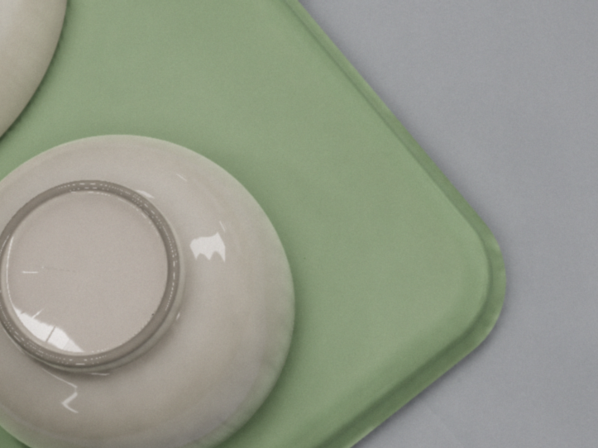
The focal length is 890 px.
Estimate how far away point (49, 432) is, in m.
0.263
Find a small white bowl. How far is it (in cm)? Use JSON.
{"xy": [165, 308], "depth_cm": 24.7}
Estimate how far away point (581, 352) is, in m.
0.318
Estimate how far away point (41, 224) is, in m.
0.257
